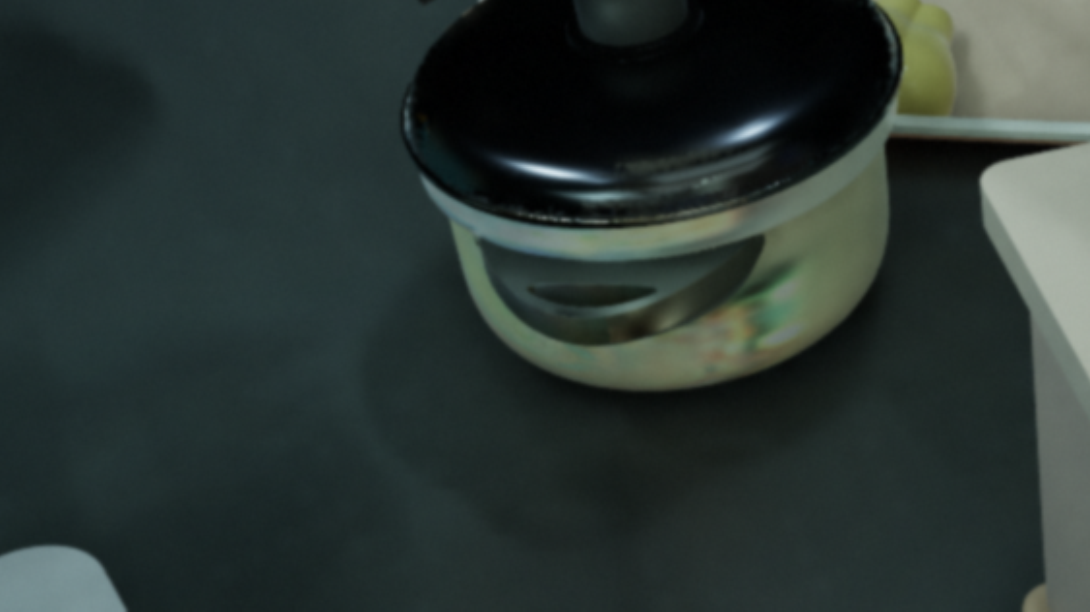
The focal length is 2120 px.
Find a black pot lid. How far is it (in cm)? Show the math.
Position in the image: (568, 53)
Opposite edges: (410, 82), (902, 82)
Span in pixels = 902 - 410 = 492 px
Physical span ≈ 11.6 cm
Distance from the camera = focal length · physical span / span in pixels = 2120 · 11.6 / 492 = 50.0 cm
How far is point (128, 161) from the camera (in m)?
0.632
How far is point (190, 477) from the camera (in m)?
0.500
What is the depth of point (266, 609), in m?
0.457
